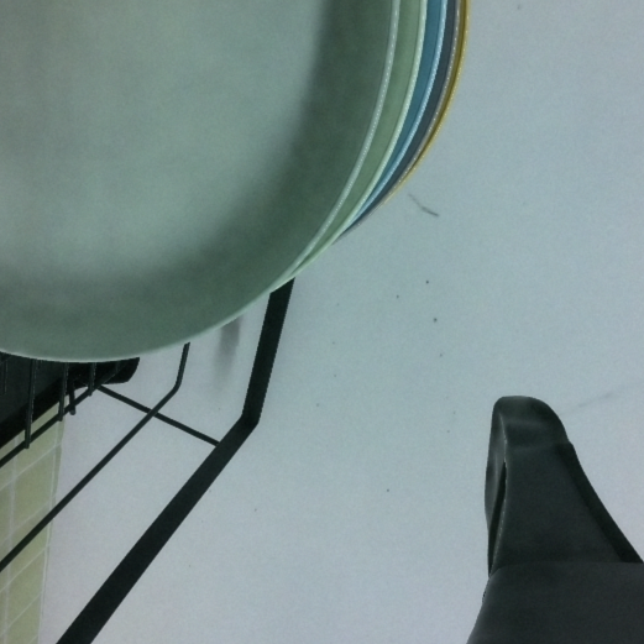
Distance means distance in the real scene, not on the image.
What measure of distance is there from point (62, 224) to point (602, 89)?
28.8cm

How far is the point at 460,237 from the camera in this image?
0.44 m

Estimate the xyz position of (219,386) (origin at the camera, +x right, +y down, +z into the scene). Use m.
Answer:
(-0.071, 0.044, 0.540)

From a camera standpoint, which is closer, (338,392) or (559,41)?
(559,41)

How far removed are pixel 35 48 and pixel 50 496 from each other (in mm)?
421

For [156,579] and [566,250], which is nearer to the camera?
[566,250]

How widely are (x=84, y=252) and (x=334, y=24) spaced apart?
0.09 metres

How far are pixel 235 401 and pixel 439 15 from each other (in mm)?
379

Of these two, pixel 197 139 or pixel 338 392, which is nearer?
pixel 197 139

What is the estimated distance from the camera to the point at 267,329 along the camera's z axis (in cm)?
46.1

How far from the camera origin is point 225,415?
549 mm

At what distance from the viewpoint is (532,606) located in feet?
0.20

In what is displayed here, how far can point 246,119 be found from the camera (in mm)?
183

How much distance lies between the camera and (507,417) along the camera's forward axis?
10.7 centimetres

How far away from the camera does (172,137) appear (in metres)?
0.19

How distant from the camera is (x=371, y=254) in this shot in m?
0.46

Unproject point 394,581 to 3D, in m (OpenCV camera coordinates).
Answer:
(0.052, 0.184, 0.560)
